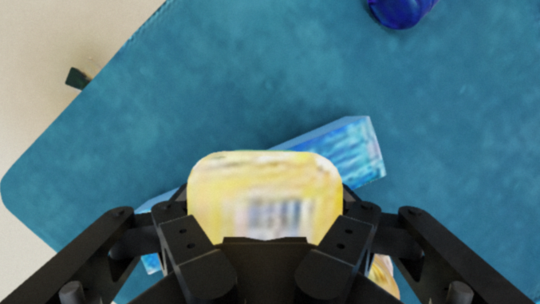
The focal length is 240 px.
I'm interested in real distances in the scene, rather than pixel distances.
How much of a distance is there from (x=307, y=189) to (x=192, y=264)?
6.1 centimetres

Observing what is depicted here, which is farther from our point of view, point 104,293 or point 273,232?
point 273,232

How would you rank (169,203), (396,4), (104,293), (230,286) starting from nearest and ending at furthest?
(230,286) < (104,293) < (169,203) < (396,4)

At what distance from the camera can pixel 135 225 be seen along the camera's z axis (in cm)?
10.1

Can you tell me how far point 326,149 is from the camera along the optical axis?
19.3 centimetres

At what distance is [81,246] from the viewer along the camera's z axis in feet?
0.26

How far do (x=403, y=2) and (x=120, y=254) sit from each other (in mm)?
247

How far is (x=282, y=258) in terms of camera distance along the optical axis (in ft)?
0.26

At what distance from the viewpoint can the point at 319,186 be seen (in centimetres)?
11.0

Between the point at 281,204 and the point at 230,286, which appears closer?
the point at 230,286

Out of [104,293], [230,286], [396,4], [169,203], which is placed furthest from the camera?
[396,4]

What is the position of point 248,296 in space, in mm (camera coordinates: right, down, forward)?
(-6, 39, 65)

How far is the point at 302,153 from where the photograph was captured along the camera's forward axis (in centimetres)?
11.1

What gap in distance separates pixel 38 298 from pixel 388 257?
0.921 feet

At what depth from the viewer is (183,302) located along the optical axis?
62 millimetres

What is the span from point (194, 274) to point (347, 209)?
7.9cm

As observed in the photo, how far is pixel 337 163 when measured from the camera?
0.20m

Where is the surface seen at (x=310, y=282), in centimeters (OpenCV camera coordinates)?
(1.0, 3.2, 5.9)

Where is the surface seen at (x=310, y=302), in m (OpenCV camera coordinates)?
(0.009, 0.034, 0.056)

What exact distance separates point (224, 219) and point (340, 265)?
6.0cm

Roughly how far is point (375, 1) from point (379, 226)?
195 mm

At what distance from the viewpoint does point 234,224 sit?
11.0 centimetres

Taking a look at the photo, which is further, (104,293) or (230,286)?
(104,293)
